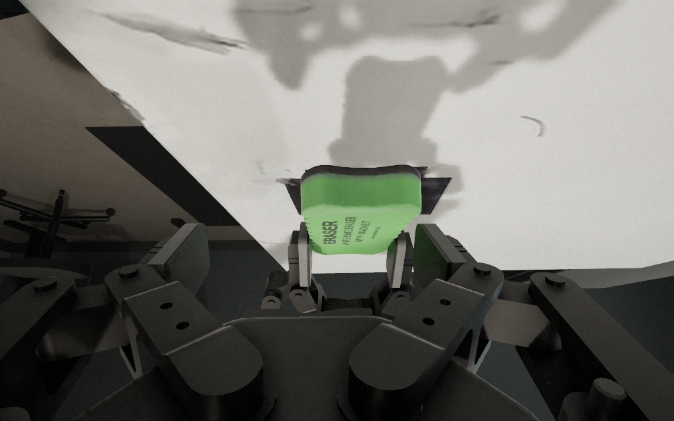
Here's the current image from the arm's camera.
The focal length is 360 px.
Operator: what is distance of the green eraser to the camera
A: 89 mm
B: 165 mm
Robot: B
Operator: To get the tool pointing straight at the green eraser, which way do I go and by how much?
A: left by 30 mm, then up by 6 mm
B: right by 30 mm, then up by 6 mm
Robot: B
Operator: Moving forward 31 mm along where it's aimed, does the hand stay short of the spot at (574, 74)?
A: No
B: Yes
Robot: B
